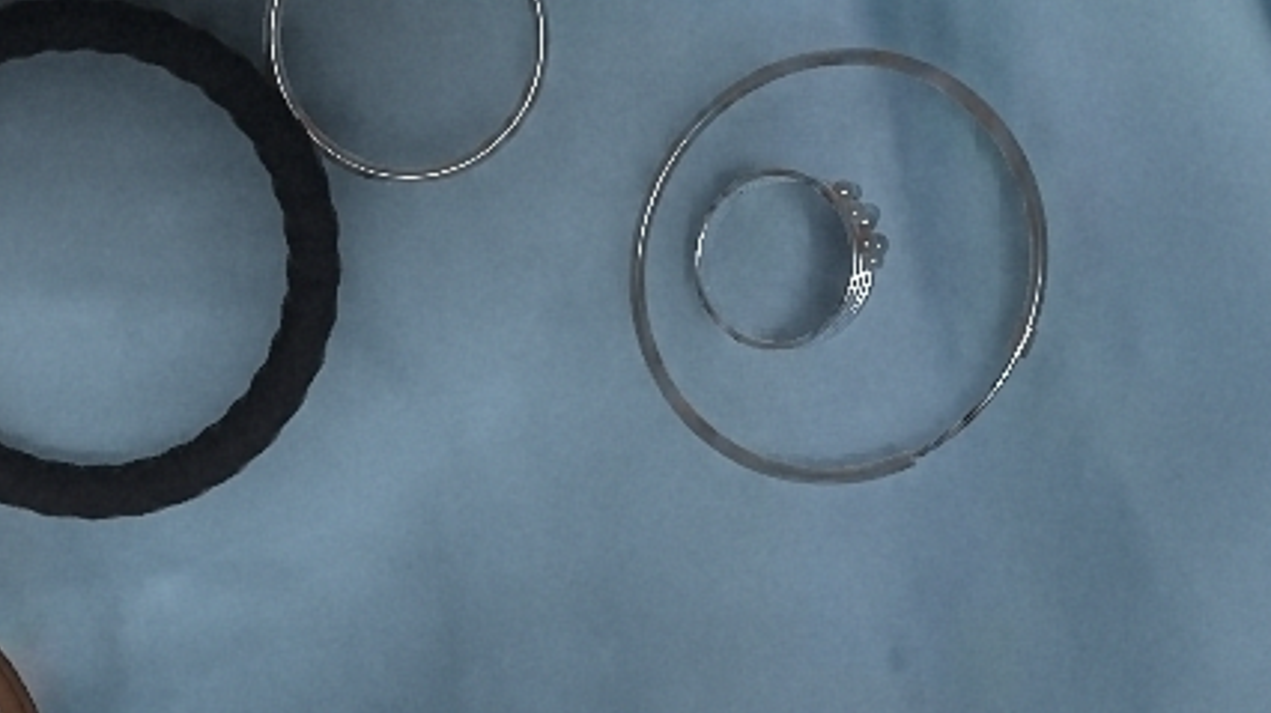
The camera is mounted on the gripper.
The real-world width of the silver beaded ring @ (839, 198) is close to 0.020 m.
In the real scene, the silver beaded ring @ (839, 198) and the black hair tie @ (67, 496) are separated by 0.088 m, point to point.
